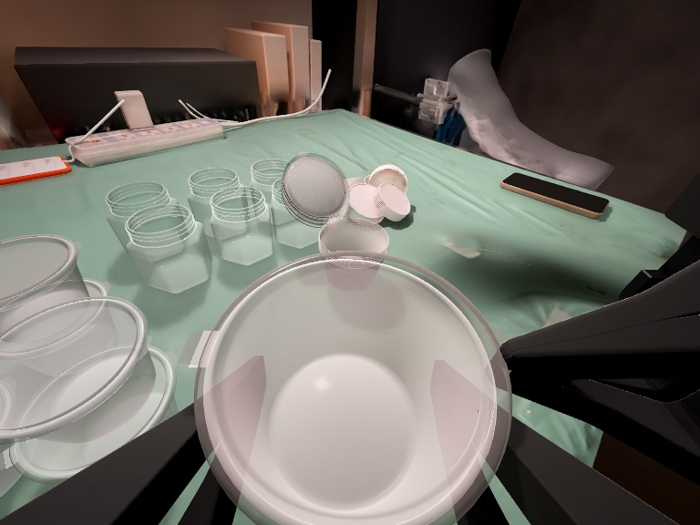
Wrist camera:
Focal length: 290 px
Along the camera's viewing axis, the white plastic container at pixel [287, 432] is 5.9 cm out.
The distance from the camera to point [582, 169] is 67.7 cm.
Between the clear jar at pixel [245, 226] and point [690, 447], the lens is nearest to point [690, 447].
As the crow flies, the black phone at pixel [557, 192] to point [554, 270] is 22.1 cm.
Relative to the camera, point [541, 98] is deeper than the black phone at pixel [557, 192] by 96.1 cm.
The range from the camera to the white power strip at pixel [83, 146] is 46.5 cm.
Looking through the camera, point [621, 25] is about 116.5 cm away.
